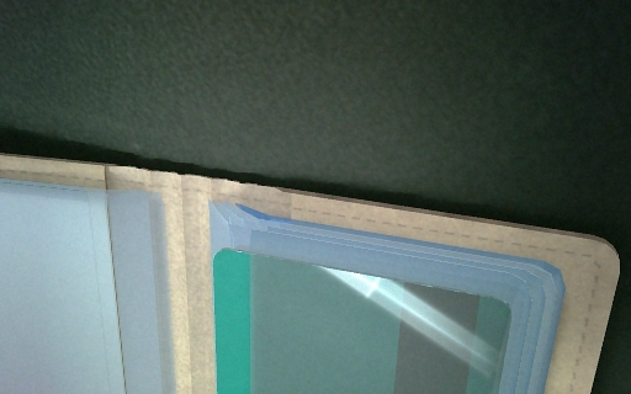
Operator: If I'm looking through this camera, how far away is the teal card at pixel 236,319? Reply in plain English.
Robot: I'd say 12.5 cm.
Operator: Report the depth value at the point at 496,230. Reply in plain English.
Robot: 11.1 cm.
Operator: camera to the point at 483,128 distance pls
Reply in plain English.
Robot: It's roughly 11.0 cm from the lens.
